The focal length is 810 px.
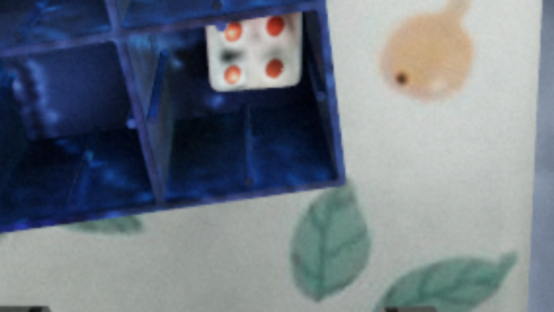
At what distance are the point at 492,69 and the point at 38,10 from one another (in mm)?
103

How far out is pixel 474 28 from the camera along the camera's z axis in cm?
18.1

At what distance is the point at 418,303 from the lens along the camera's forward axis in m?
0.214

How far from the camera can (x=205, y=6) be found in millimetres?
124

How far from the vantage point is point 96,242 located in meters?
0.200

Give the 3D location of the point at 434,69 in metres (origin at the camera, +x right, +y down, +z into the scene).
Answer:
(0.035, -0.019, 0.185)

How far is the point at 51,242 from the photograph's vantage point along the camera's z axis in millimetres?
199

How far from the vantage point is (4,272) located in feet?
0.664

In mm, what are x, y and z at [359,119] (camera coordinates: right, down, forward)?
(19, -8, 189)

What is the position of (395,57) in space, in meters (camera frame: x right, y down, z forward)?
(0.026, -0.022, 0.183)

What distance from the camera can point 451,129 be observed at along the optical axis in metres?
0.192

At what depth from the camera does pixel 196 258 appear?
0.204 metres

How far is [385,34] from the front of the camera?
0.180 m
